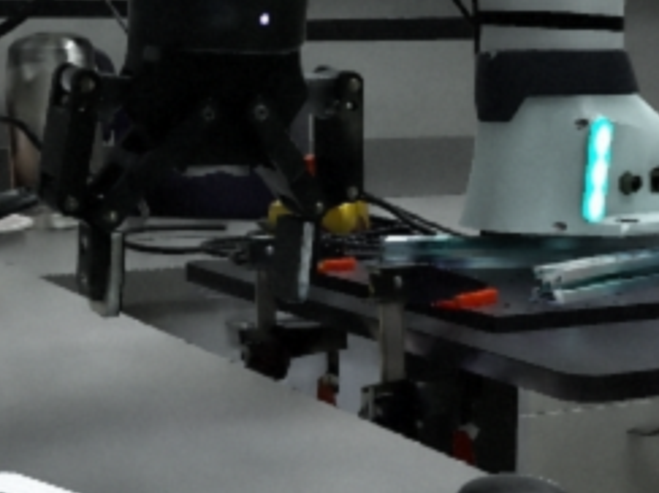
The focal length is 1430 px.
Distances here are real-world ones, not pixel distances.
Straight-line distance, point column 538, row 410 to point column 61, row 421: 1.11m.
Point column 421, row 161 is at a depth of 2.49m.
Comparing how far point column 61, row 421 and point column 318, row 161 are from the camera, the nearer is point column 318, row 161.
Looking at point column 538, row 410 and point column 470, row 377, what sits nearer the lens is point column 470, row 377.
